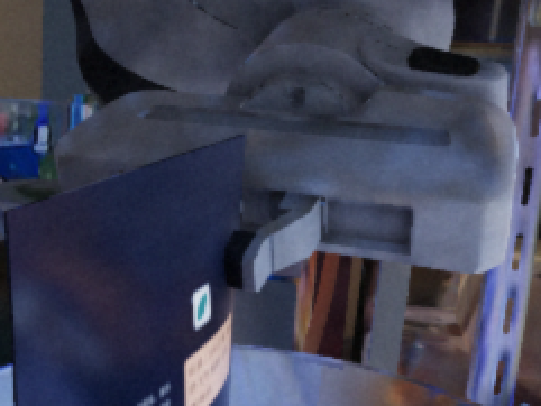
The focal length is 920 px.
Depth-wise, the dark flat packet at (135, 272) or the surface at (479, 66): which comes first?
Answer: dark flat packet at (135, 272)
How much distance separates the camera from the surface at (384, 265)? I need it in millimetres. Digits only.
Answer: 1061
Give me the depth of the surface at (196, 250). I need it in millimetres. Digits only.
Answer: 326
Give the depth of the surface at (468, 357) relative to the camera. I need it in millimetres. Digits only.
Answer: 1385
How far is the surface at (324, 243) from where the picture was taken? I need it in millimetres. Digits only.
Answer: 389
